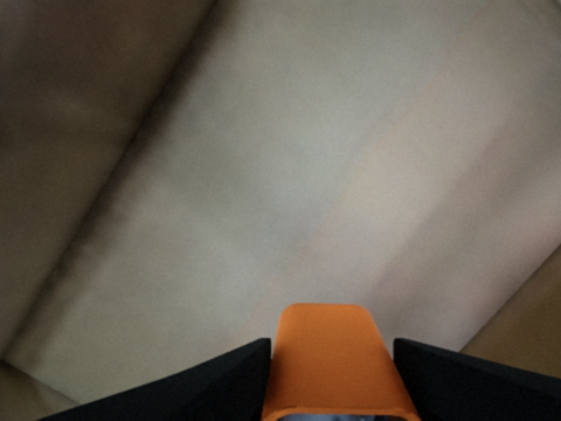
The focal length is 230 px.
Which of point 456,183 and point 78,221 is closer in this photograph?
point 456,183

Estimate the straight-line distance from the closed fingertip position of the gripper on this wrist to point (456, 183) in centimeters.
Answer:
12.0

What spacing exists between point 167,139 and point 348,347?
0.136 metres

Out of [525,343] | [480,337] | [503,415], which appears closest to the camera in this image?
[503,415]

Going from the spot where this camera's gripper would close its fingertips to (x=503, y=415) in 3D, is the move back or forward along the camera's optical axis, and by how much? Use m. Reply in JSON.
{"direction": "back", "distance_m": 0.034}

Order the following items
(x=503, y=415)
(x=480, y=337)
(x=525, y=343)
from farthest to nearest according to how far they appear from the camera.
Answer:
1. (x=480, y=337)
2. (x=525, y=343)
3. (x=503, y=415)

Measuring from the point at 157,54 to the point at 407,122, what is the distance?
130 mm

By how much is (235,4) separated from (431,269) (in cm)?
18.3

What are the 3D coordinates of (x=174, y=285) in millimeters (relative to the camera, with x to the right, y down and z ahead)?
(-63, 47, 152)

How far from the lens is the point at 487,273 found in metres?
0.125

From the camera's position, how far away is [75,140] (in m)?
0.114

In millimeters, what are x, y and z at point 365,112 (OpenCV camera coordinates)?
(48, -54, 121)

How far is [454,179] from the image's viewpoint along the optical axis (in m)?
0.120

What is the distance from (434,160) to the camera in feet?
0.393

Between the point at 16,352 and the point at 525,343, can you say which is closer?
the point at 525,343

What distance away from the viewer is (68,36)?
87 millimetres

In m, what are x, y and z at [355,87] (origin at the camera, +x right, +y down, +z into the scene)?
(0.042, -0.067, 0.120)

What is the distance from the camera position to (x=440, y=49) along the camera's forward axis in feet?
0.365

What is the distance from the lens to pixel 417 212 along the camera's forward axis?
0.125m

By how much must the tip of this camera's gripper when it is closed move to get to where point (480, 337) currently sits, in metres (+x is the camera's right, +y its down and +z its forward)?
(0.111, 0.039, 0.069)

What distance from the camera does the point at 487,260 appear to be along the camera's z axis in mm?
124

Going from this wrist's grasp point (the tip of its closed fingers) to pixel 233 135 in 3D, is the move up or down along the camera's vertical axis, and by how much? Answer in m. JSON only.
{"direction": "up", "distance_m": 0.082}

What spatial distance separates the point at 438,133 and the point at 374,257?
7.9 centimetres

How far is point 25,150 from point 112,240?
0.066m

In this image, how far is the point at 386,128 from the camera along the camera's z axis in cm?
12.1

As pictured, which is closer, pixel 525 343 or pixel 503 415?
pixel 503 415
